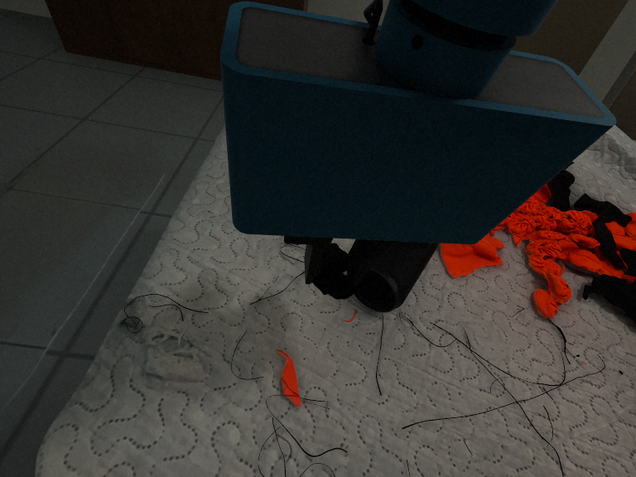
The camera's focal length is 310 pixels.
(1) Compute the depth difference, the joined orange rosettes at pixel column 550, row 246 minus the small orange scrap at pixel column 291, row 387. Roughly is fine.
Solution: How much farther the joined orange rosettes at pixel column 550, row 246 is than the small orange scrap at pixel column 291, row 387 from the camera: 5 in.
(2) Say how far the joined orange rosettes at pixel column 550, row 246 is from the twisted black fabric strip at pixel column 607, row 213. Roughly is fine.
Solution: The actual distance between the joined orange rosettes at pixel column 550, row 246 and the twisted black fabric strip at pixel column 607, row 213 is close to 5 in.
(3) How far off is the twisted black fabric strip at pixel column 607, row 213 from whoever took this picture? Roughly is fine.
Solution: In this image, the depth of the twisted black fabric strip at pixel column 607, row 213 is roughly 17 in.
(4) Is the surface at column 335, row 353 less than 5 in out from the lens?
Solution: No.
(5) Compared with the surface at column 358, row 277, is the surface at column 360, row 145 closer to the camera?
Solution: Yes.
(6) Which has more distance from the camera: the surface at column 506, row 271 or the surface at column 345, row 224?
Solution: Comparing the surface at column 345, row 224 with the surface at column 506, row 271, the object at greater depth is the surface at column 506, row 271.
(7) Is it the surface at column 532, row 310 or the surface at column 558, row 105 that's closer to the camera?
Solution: In this photo, of the surface at column 532, row 310 and the surface at column 558, row 105, the one closer to the camera is the surface at column 558, row 105.
